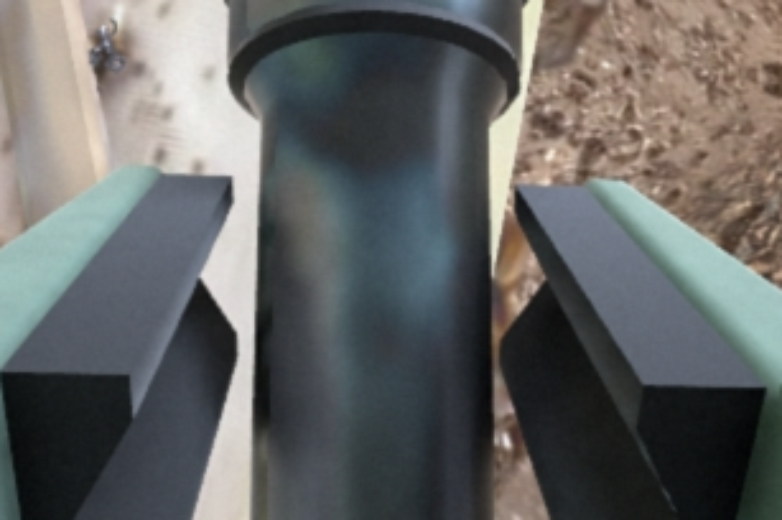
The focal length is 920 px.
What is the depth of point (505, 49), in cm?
9.5
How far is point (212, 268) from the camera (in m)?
0.159
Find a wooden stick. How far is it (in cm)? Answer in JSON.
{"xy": [39, 80], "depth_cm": 15.9}
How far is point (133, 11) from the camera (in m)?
0.171
